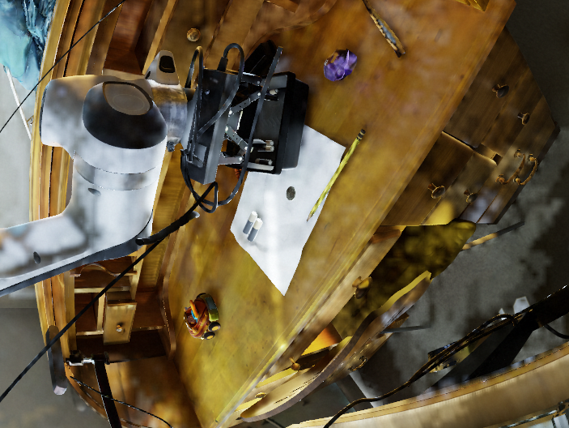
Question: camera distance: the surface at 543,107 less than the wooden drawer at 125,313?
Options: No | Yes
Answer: Yes

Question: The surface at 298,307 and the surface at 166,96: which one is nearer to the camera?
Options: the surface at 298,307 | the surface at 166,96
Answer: the surface at 166,96

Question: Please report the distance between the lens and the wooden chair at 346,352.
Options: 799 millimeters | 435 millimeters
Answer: 435 millimeters

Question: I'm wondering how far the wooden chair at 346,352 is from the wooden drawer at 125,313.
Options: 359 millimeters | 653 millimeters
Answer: 653 millimeters

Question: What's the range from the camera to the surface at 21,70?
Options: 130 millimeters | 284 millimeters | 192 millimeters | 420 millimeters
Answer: 420 millimeters

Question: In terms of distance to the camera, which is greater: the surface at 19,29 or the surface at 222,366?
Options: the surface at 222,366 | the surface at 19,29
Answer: the surface at 222,366

